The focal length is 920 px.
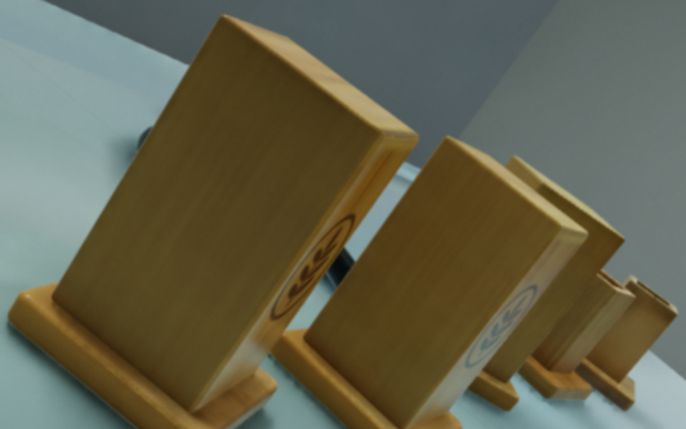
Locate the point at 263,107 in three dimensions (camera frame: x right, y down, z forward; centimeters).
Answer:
(-1.6, -2.2, 18.9)

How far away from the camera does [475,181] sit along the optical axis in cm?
26.0

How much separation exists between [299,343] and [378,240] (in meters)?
0.040

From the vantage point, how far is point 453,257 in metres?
0.261

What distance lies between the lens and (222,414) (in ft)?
0.688

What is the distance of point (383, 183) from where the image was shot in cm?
21.9

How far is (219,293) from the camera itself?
0.195 meters

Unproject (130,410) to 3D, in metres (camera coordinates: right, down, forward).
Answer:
(-0.047, 0.043, 0.197)

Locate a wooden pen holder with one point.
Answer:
[319,371]

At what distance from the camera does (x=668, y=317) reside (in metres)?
0.508

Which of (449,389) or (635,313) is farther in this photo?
(635,313)

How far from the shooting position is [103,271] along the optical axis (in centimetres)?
20.2

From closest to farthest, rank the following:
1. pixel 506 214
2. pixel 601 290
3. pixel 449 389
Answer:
pixel 506 214 < pixel 449 389 < pixel 601 290

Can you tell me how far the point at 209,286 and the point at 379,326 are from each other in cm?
8.6

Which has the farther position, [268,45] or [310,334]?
[310,334]

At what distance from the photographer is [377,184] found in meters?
0.213

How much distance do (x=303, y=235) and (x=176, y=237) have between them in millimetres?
29

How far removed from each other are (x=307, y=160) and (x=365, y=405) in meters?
0.105
